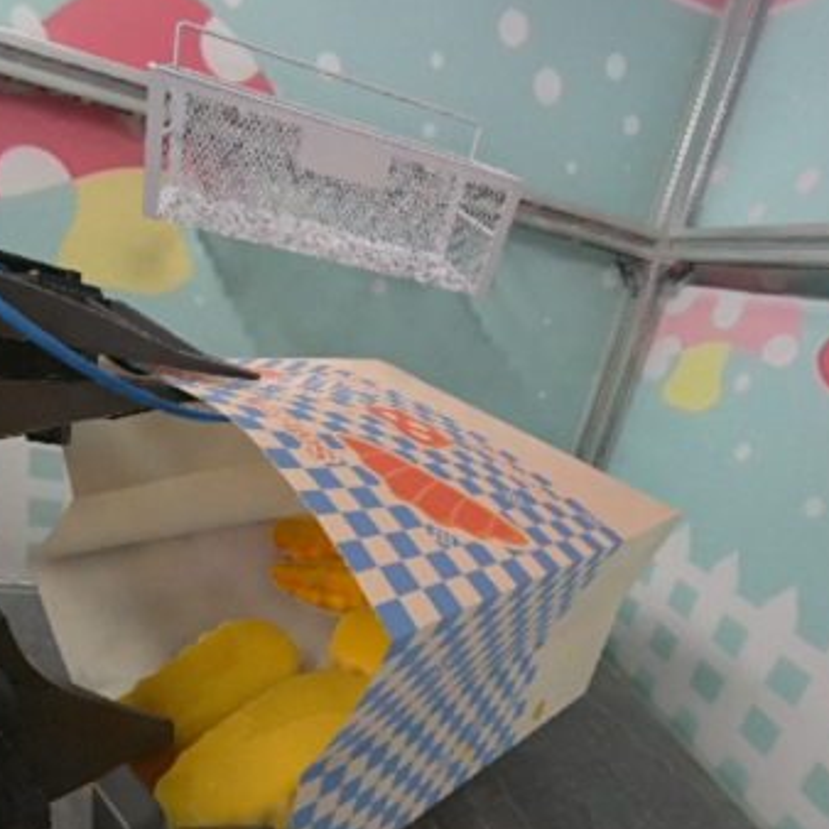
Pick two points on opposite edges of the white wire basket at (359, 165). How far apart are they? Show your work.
Real span ≈ 24.3 cm
Edge pixels: (147, 113), (507, 233)
Apparent span = √((507 − 147)² + (233 − 113)²) = 379 px
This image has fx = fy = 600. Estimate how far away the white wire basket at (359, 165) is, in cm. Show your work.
Distance = focal length × real span ÷ apparent span = 600 × 24.3 ÷ 379 = 38.5 cm
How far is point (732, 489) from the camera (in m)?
0.546
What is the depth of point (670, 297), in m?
0.639
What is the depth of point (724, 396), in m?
0.565
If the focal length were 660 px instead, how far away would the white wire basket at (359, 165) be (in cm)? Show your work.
Distance = focal length × real span ÷ apparent span = 660 × 24.3 ÷ 379 = 42.3 cm
